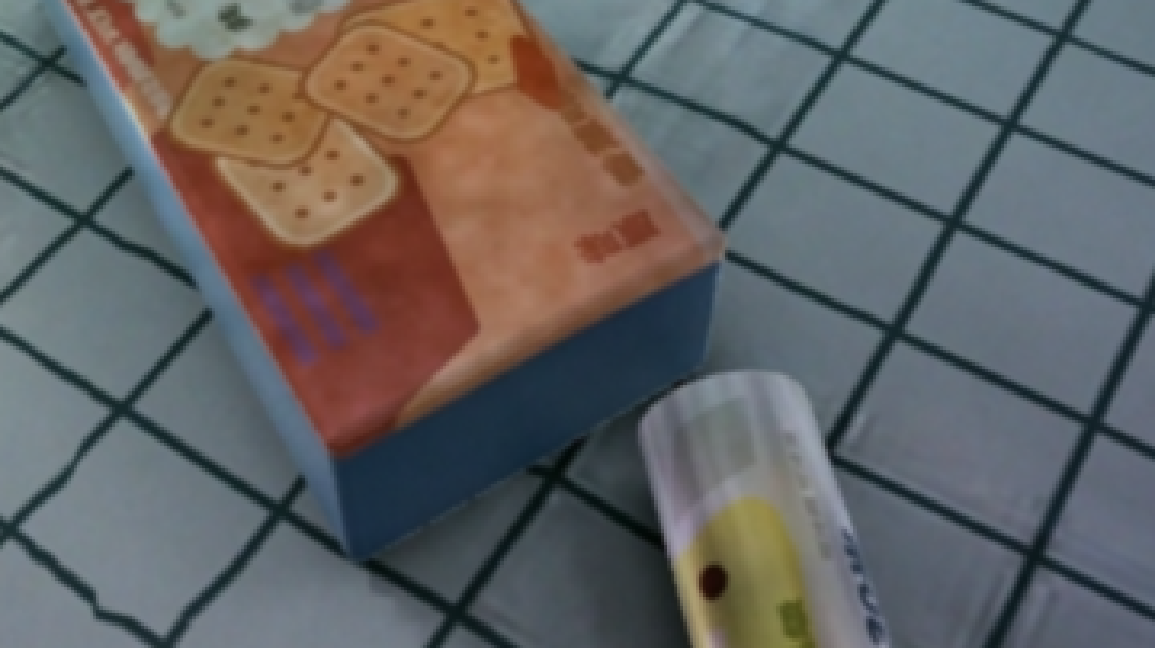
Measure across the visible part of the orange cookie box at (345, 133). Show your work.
Physical size ≈ 10.1 cm
Edges: (167, 233), (540, 25)
Apparent size = √((540 - 167)² + (233 - 25)²) = 427 px
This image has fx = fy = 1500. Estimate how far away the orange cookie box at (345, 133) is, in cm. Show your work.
Depth = focal length · physical size / apparent size = 1500 · 10.1 / 427 = 35.5 cm
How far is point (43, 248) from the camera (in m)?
0.387
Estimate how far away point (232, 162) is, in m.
0.330
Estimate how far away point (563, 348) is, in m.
0.304
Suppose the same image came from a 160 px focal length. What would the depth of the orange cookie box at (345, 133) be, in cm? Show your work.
Depth = focal length · physical size / apparent size = 160 · 10.1 / 427 = 3.8 cm
